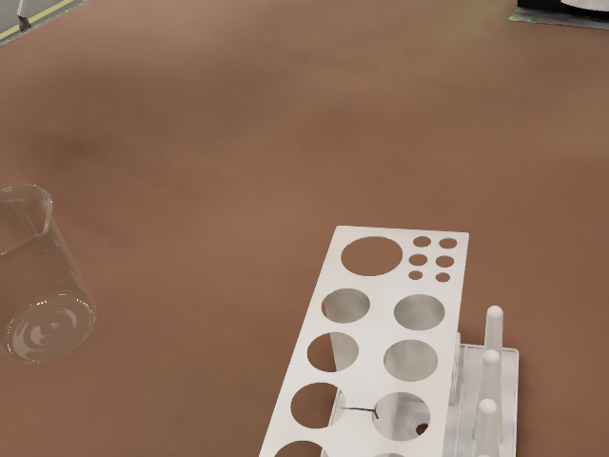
The distance from the camera to the white test tube rack near (397, 364) is 14.8 inches.
A string stretched from the clear beaker near (17, 288) to the white test tube rack near (397, 364) would measure 9.1 inches.
The clear beaker near (17, 288) appears at a camera distance of 16.5 inches.
